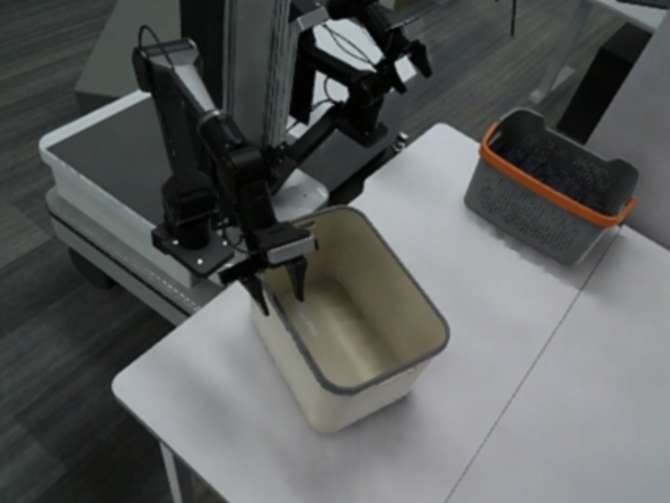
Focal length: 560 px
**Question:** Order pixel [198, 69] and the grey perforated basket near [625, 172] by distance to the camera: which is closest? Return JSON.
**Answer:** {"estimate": "pixel [198, 69]"}

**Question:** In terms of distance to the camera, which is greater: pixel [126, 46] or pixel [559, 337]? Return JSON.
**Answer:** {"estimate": "pixel [126, 46]"}

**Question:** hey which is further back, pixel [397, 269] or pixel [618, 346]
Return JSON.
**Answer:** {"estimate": "pixel [618, 346]"}

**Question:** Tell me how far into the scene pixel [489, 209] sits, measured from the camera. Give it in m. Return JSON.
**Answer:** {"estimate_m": 1.41}

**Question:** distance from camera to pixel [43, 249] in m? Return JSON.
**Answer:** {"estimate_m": 2.09}

